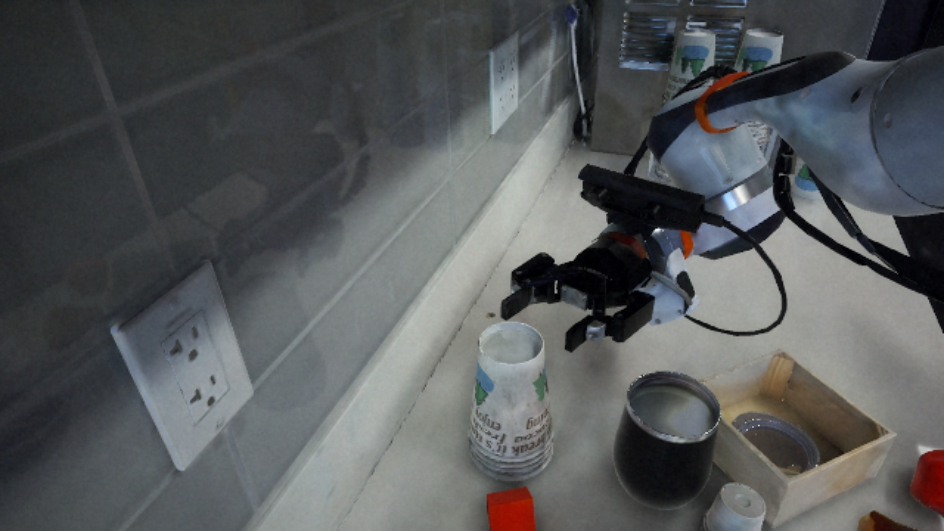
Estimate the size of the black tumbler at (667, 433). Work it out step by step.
Real size ≈ 12.4 cm
Edge pixels: (649, 507), (682, 374)
Size in the image = √((682 − 649)² + (507 − 374)²) = 137 px
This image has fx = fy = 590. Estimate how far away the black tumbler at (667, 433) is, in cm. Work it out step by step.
Depth = focal length × real size / size in the image = 590 × 12.4 / 137 = 53.4 cm
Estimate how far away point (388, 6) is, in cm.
50.7
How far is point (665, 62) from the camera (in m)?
1.133
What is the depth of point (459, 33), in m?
0.661
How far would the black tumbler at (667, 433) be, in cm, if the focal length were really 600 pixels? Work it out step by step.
Depth = focal length × real size / size in the image = 600 × 12.4 / 137 = 54.3 cm
